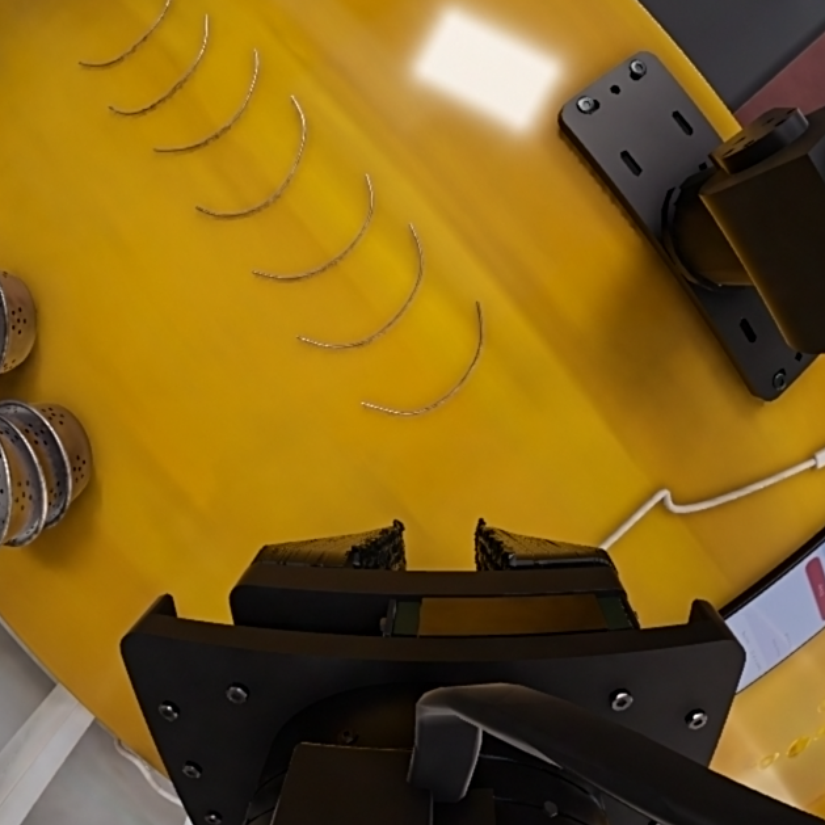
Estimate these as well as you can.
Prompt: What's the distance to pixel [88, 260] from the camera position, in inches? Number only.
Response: 10.3

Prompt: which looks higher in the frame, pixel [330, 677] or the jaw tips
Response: the jaw tips

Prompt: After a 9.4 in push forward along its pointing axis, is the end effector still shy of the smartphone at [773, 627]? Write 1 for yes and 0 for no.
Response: 0

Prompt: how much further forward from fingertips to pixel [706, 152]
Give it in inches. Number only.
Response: 4.4

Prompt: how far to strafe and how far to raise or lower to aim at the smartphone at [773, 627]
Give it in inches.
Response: right: 8.6, down: 5.3

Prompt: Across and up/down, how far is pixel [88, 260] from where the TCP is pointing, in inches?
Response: left: 7.9, up: 4.1

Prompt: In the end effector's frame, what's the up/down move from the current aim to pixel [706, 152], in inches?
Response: up: 6.2

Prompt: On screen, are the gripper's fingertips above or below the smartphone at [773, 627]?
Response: above

